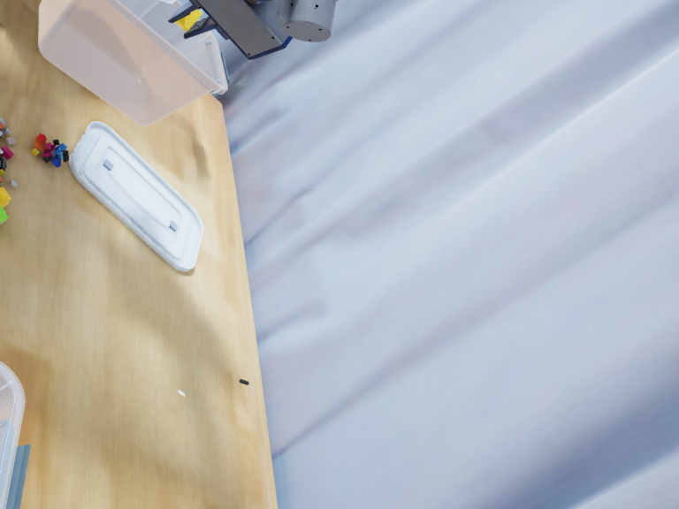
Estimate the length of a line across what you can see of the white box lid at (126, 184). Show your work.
Physical size ≈ 25.5 cm
Edges: (79, 139), (197, 253)
Size in the image = √((197 − 79)² + (253 − 139)²) = 164 px
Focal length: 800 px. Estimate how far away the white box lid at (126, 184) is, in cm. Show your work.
Depth = focal length × physical size / size in the image = 800 × 25.5 / 164 = 124.4 cm
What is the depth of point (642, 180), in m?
0.985
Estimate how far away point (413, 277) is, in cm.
112.0
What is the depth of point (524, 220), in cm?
104.3
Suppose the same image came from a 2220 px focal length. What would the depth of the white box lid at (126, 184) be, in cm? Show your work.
Depth = focal length × physical size / size in the image = 2220 × 25.5 / 164 = 345.2 cm
